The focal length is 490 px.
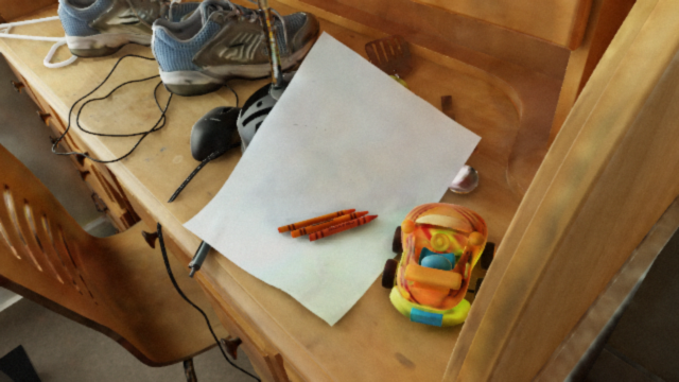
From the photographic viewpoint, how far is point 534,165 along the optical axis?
0.542 m

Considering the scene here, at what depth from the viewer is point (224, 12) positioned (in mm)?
715

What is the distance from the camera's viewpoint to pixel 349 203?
0.543 meters

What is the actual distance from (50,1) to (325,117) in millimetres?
901

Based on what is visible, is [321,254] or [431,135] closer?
[321,254]

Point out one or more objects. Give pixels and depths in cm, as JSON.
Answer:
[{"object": "white paper", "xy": [352, 88], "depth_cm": 54.9}, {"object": "black cord", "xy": [158, 229], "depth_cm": 58.7}, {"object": "black computer mouse", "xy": [218, 136], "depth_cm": 63.2}, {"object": "orange toy car", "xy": [435, 299], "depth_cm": 40.7}, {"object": "orange crayon", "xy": [345, 219], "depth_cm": 52.2}]

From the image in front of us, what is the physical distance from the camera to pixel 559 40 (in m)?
0.457

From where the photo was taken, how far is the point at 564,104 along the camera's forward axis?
20.09 inches

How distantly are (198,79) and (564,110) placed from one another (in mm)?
511

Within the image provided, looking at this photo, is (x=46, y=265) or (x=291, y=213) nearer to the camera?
(x=291, y=213)

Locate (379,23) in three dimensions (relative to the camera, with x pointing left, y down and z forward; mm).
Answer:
(-68, -284, 824)

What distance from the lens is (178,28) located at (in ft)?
2.440

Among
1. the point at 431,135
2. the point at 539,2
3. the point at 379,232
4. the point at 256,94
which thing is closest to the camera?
the point at 539,2

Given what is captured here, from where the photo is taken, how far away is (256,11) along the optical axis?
0.763 m

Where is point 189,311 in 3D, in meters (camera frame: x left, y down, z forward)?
(0.279, 0.224, 0.901)

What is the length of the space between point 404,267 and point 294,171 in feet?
0.613

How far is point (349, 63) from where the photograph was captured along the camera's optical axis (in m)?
0.547

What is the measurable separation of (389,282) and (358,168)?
0.152 metres
